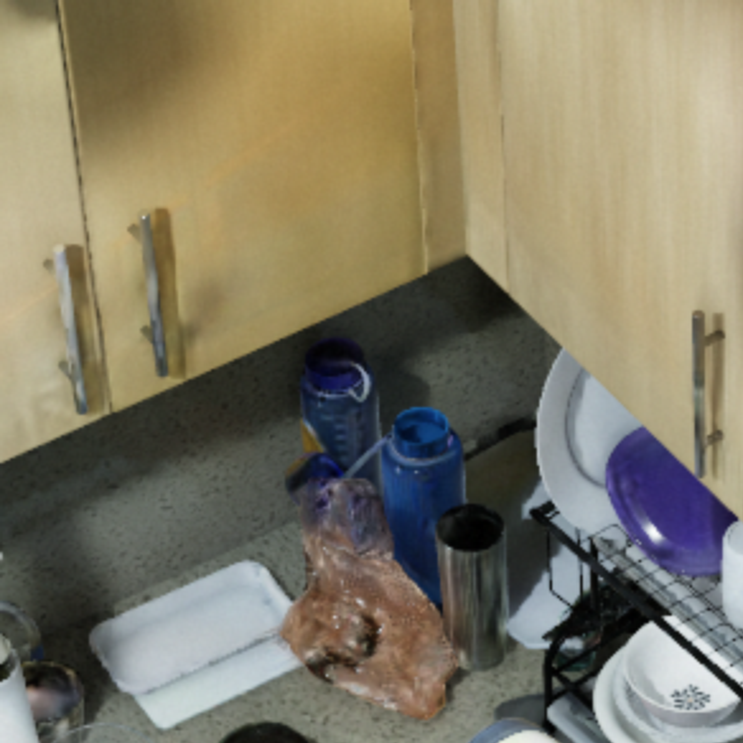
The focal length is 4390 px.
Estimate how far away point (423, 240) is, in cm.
443.0
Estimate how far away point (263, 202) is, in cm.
426.5
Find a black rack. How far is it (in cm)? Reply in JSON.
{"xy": [698, 604], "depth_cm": 457.6}
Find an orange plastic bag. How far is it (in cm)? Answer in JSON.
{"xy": [349, 543], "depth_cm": 478.5}
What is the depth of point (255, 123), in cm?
419.6
